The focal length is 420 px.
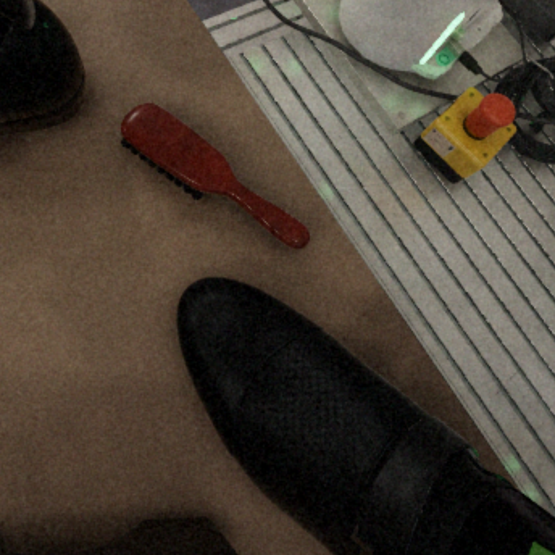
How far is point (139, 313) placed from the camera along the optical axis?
11.05 inches

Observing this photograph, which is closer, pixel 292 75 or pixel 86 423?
pixel 86 423

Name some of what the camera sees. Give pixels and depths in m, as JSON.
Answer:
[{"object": "red shoe brush", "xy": [210, 173], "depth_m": 0.270}, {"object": "black shoe", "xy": [279, 388], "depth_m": 0.242}, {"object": "emergency stop button", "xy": [455, 142], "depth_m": 0.425}]

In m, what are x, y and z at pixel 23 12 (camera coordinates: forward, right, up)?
(0.201, -0.135, 0.143)

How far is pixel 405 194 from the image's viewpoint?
47.1cm

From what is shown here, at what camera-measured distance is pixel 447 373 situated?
45.1 cm

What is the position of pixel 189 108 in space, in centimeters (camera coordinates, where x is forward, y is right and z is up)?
(30.4, -6.8, 13.4)

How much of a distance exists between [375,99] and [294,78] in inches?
3.97

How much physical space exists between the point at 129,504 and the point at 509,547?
21.6cm

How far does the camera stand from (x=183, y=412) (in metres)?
0.278

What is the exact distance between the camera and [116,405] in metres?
0.272

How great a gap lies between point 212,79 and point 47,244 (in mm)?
170

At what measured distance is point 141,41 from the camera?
0.999 feet

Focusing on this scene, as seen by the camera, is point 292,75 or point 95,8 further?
point 292,75

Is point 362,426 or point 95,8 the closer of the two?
point 362,426

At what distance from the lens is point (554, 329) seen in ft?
1.568

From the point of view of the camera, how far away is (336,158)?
462 mm

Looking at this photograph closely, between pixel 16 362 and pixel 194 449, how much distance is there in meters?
0.118
